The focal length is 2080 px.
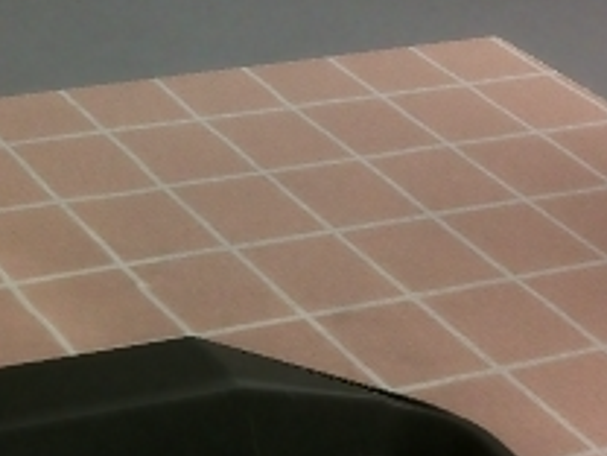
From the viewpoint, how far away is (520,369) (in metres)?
0.630

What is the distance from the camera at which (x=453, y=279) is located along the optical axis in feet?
2.225

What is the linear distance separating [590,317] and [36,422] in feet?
0.710

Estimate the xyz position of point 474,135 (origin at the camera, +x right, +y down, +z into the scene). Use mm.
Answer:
(63, -34, 784)

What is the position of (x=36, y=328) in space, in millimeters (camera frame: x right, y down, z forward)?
(-79, 30, 617)

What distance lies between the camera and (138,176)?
2.360 feet

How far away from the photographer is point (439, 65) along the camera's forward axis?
2.766 feet

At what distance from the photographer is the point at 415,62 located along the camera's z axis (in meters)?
0.843

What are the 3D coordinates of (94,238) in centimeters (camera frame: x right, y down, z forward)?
(-6.8, 0.3, 67.4)

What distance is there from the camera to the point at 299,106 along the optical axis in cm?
79.0

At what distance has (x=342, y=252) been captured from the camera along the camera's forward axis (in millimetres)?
686

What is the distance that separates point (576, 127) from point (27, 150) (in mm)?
212

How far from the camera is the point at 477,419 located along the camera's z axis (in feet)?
1.973

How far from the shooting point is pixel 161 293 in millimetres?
646
